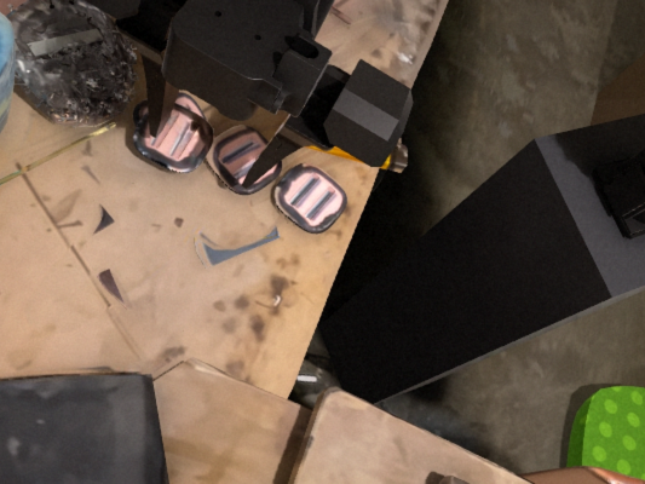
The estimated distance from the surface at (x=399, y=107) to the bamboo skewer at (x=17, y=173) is 227mm.
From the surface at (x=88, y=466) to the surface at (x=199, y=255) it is 136mm.
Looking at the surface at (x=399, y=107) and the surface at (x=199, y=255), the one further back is the surface at (x=199, y=255).
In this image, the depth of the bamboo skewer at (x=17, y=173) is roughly 418mm.
